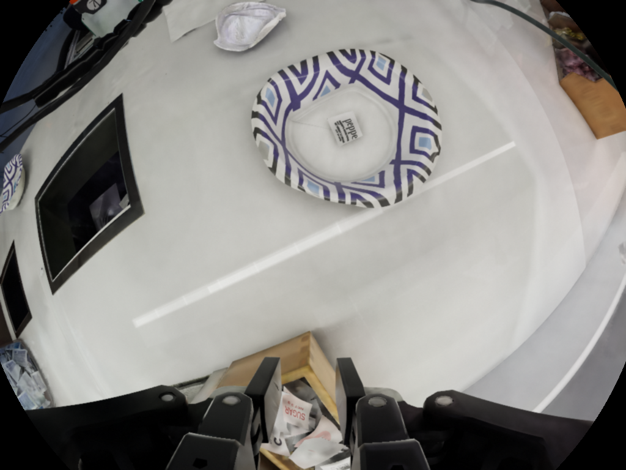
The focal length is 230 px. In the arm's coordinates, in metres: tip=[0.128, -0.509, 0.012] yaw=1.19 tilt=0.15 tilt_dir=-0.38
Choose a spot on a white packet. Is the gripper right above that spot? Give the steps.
White packet: pixel (312, 459)
Where the gripper would land: (310, 305)
Error right in the picture ~ 0.002 m
Error up in the picture ~ -0.144 m
Picture right, in the arm's axes = (cos(yaw), sin(yaw)) = (cos(1.19), sin(1.19)) = (0.372, 0.928)
Picture up, in the arm's axes = (-sin(yaw), cos(yaw)) = (-0.928, 0.372)
Move = error right * picture right + error up * picture up = 0.002 * (0.372, 0.928) + (-0.144) * (-0.928, 0.372) = (0.134, -0.052) m
New position = tip + move = (0.128, -0.509) + (0.134, -0.052) = (0.262, -0.561) m
Distance to move = sqrt(0.134**2 + (-0.052)**2) = 0.144 m
Lined up (within 0.02 m)? 0.144 >= 0.02, so no
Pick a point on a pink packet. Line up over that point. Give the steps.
Pink packet: pixel (330, 432)
Where the gripper would land: (310, 305)
Error right in the picture ~ 0.017 m
Error up in the picture ~ -0.105 m
Picture right, in the arm's axes = (cos(yaw), sin(yaw)) = (cos(1.19), sin(1.19)) = (0.372, 0.928)
Picture up, in the arm's axes = (-sin(yaw), cos(yaw)) = (-0.928, 0.372)
Move = error right * picture right + error up * picture up = 0.017 * (0.372, 0.928) + (-0.105) * (-0.928, 0.372) = (0.104, -0.023) m
New position = tip + move = (0.128, -0.509) + (0.104, -0.023) = (0.232, -0.532) m
Distance to move = sqrt(0.104**2 + (-0.023)**2) = 0.107 m
Lined up to begin with (within 0.02 m)? 0.107 >= 0.02, so no
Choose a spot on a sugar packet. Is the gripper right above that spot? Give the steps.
Sugar packet: pixel (291, 402)
Where the gripper would land: (310, 305)
Error right in the picture ~ -0.015 m
Error up in the picture ~ -0.063 m
Picture right, in the arm's axes = (cos(yaw), sin(yaw)) = (cos(1.19), sin(1.19)) = (0.372, 0.928)
Picture up, in the arm's axes = (-sin(yaw), cos(yaw)) = (-0.928, 0.372)
Move = error right * picture right + error up * picture up = -0.015 * (0.372, 0.928) + (-0.063) * (-0.928, 0.372) = (0.053, -0.037) m
New position = tip + move = (0.128, -0.509) + (0.053, -0.037) = (0.181, -0.546) m
Distance to move = sqrt(0.053**2 + (-0.037)**2) = 0.065 m
Lined up (within 0.02 m)? 0.065 >= 0.02, so no
